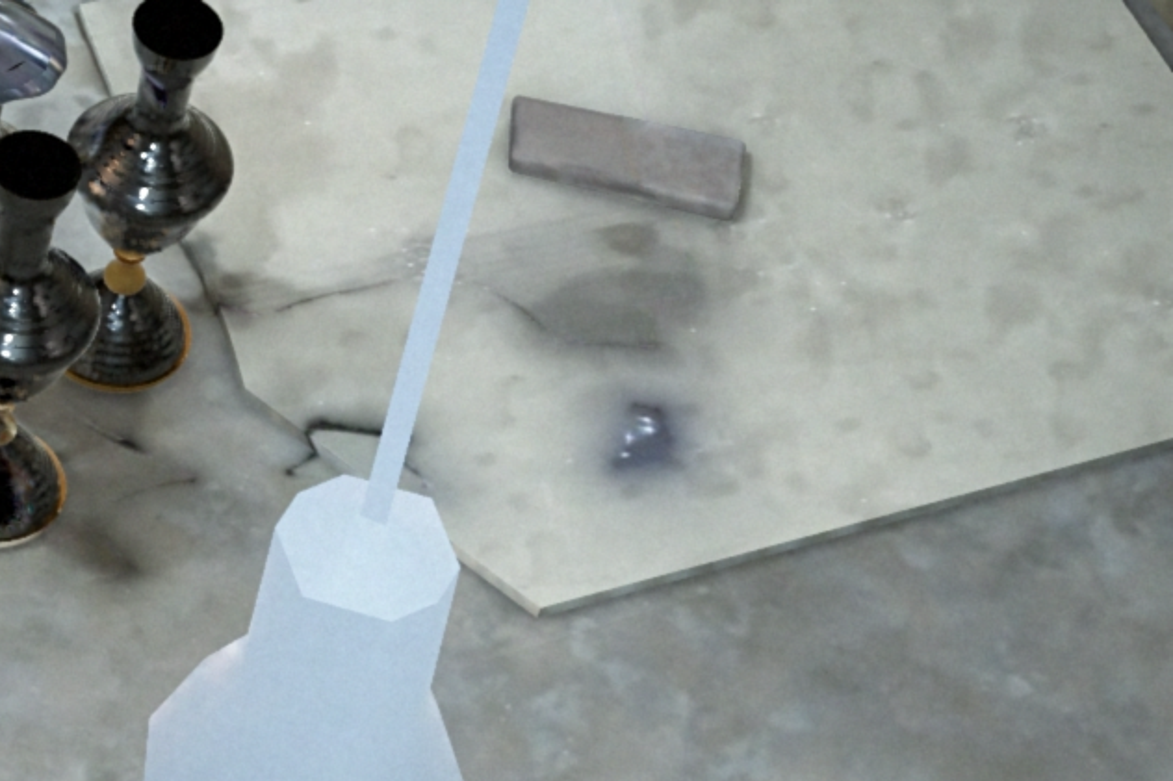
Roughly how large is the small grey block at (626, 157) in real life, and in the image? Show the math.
Real size: about 16.5 cm
Edges: (508, 132), (740, 182)
Size in the image = sqrt((740 - 508)^2 + (182 - 132)^2) = 237 px
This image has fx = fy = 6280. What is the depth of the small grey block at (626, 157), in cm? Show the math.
Distance = focal length * real size / size in the image = 6280 * 16.5 / 237 = 437.2 cm
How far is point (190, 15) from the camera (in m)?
4.017
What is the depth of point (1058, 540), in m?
4.262
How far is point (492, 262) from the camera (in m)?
4.323
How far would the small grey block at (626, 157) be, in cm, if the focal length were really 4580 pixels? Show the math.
Distance = focal length * real size / size in the image = 4580 * 16.5 / 237 = 318.9 cm
